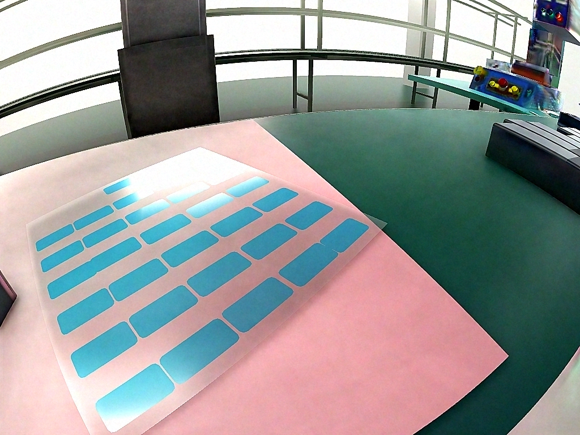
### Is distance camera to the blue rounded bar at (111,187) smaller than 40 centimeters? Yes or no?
yes

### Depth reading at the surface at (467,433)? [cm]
7.4

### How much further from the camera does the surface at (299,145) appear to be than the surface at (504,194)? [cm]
8.0

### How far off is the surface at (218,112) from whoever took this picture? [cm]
42.2

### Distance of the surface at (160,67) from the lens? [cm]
34.6

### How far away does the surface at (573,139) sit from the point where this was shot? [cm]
27.8

